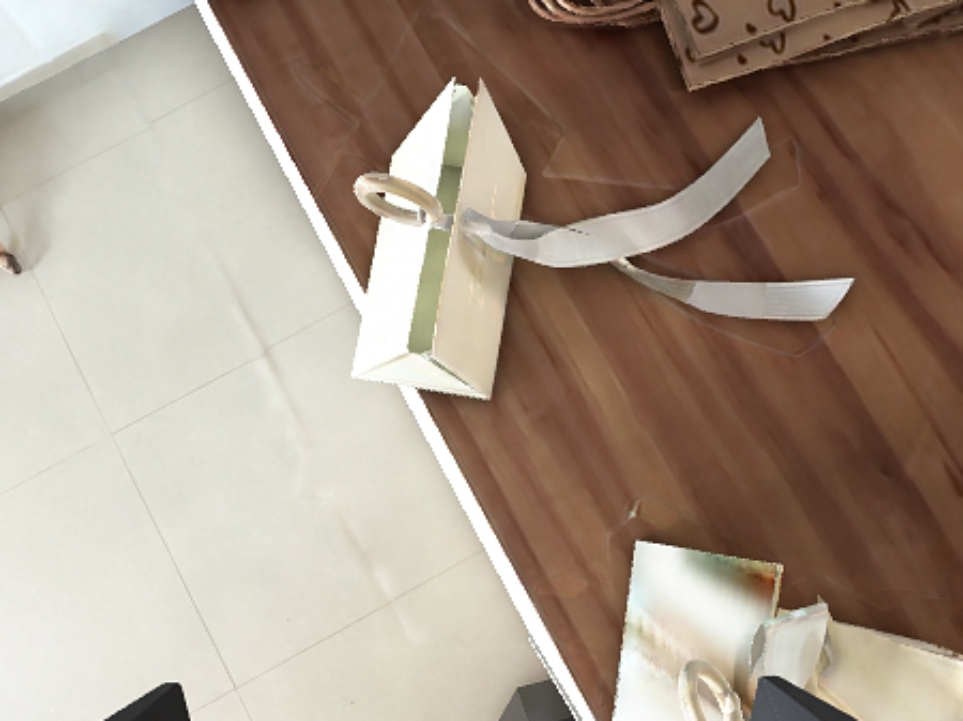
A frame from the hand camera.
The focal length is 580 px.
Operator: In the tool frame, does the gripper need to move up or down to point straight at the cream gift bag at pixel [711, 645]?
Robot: Move down.
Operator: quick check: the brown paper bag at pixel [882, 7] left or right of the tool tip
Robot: Right for the brown paper bag at pixel [882, 7].
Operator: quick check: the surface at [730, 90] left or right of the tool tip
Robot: Right for the surface at [730, 90].
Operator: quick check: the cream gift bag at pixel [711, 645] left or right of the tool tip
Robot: Right for the cream gift bag at pixel [711, 645].
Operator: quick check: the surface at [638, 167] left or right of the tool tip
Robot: Right for the surface at [638, 167].
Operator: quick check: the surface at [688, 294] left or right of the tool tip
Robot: Right for the surface at [688, 294].
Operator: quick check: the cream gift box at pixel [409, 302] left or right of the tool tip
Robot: Left for the cream gift box at pixel [409, 302].
